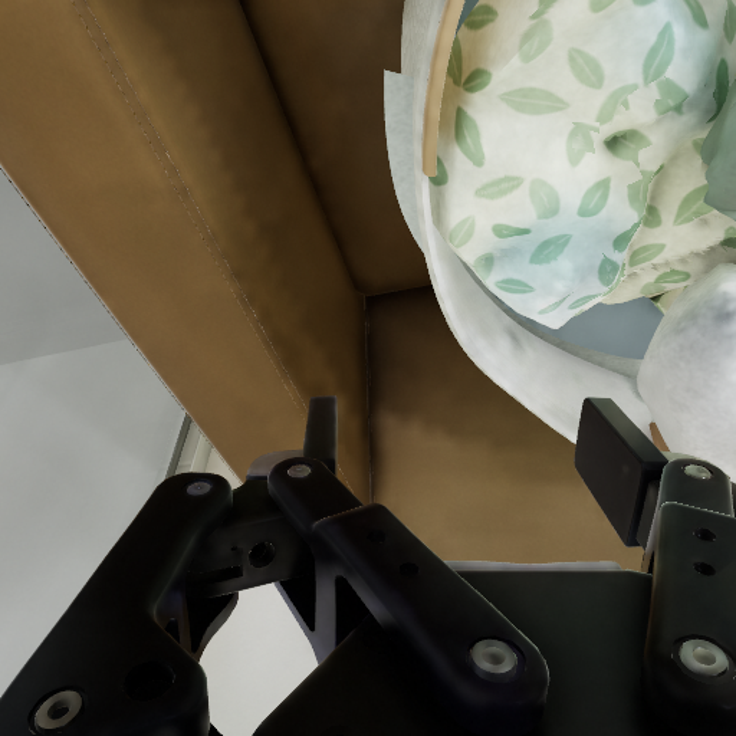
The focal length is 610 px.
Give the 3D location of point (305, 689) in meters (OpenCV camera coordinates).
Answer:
(-0.008, 0.040, 0.076)

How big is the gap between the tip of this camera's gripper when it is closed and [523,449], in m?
0.451

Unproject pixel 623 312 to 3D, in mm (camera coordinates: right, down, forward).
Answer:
(154, -33, 370)

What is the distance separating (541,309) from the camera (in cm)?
26.8

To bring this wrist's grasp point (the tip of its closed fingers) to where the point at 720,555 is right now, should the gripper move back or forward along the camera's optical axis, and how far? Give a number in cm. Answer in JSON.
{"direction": "back", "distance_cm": 8.2}

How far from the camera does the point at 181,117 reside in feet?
1.233

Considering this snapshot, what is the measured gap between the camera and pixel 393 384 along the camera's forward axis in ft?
2.258

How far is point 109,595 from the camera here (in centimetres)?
8.6

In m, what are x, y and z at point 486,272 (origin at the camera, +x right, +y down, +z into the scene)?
(0.051, -0.041, 0.263)

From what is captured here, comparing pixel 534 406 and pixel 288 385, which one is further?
pixel 288 385

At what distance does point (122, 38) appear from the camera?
32.6 centimetres

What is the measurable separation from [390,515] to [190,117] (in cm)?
36.0

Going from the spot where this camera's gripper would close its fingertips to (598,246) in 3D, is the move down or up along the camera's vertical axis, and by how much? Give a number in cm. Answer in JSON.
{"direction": "up", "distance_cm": 6.4}

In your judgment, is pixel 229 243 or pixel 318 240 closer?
pixel 229 243

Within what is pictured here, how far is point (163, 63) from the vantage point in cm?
36.3

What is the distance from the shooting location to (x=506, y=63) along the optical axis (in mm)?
201

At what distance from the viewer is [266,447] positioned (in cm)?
54.5

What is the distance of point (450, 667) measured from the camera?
0.071m

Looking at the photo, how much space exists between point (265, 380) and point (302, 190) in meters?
0.221

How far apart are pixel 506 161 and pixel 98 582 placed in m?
0.201

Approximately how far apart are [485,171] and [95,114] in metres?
0.226

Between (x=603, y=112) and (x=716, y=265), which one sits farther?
(x=716, y=265)

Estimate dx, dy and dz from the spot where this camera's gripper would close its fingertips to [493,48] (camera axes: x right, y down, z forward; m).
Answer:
(0.018, -0.120, 0.030)

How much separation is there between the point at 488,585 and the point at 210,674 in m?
0.790

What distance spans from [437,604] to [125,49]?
13.66 inches

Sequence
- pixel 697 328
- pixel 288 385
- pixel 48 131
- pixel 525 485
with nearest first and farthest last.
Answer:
pixel 697 328
pixel 48 131
pixel 288 385
pixel 525 485

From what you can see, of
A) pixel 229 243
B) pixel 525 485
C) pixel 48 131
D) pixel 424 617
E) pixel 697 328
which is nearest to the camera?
pixel 424 617
